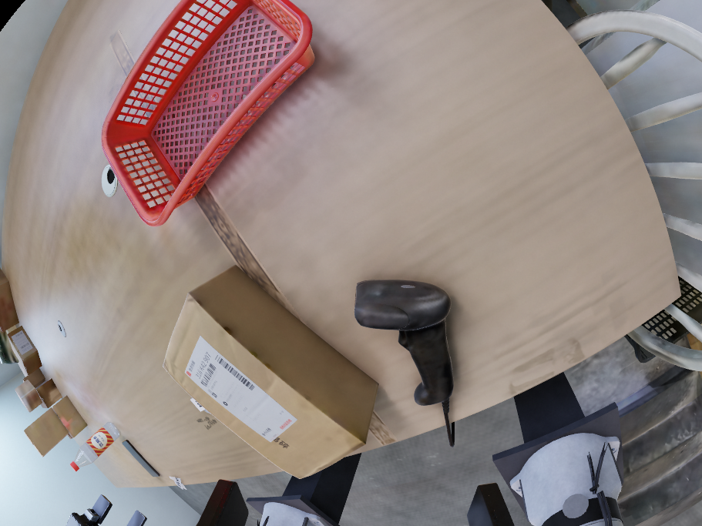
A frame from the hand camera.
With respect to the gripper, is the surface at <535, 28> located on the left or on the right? Right.
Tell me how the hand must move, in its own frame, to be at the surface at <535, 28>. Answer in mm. Right: 171 millimetres, up: 299 millimetres, forward: 176 millimetres.
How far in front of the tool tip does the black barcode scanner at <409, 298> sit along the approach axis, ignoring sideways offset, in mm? 179 millimetres.
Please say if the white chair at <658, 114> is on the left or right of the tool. Right.
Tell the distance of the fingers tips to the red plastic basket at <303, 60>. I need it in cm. 31.8 centimetres.
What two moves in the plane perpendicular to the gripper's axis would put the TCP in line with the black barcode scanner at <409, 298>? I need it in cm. Right: 4.2 centimetres, up: 2.1 centimetres.
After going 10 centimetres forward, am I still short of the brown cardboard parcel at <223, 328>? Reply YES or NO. YES.
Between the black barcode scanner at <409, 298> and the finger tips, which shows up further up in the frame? The black barcode scanner at <409, 298>.
